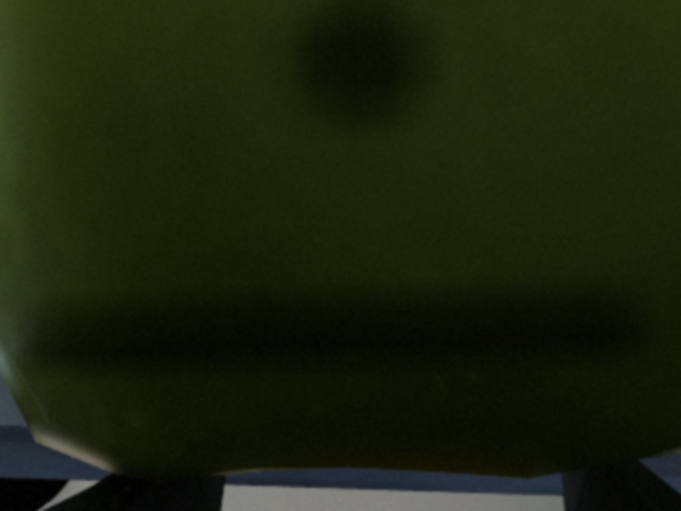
<question>Estimate how far from the lens pixel x=533, y=440 is. I need it in m. Format: JSON</question>
<answer>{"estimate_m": 0.103}</answer>
<question>Check whether the distance from the camera to pixel x=662, y=229 exceeds 0.06 m. Format: JSON</question>
<answer>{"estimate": true}</answer>
<question>Any idea how far pixel x=11, y=358 is from pixel x=372, y=34? I need it in m. Format: JSON</question>
<answer>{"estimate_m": 0.053}</answer>
<question>What's the distance from my viewpoint to pixel x=67, y=192? I need it in m. Format: JSON</question>
<answer>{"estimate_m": 0.103}</answer>
<question>Can you measure pixel x=533, y=440 to pixel x=462, y=435? I need it in m. Format: JSON</question>
<answer>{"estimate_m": 0.008}</answer>
<question>I'd like the distance from the camera to pixel x=462, y=435. I need it in m. Format: JSON</question>
<answer>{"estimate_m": 0.103}</answer>
<question>Is it more than 0.19 m from the camera to pixel x=372, y=34? Format: JSON</question>
<answer>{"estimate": false}</answer>
